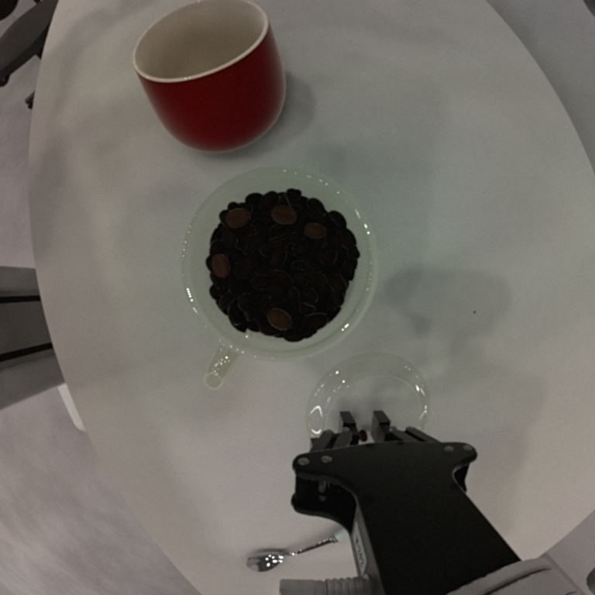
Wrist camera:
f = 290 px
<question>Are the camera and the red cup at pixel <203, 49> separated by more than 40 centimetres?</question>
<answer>No.</answer>
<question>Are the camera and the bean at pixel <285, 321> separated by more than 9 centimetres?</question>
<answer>Yes.</answer>
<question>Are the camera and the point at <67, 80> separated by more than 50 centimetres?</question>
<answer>No.</answer>
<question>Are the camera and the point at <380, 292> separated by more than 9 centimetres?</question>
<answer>Yes.</answer>
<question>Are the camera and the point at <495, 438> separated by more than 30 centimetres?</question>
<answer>No.</answer>
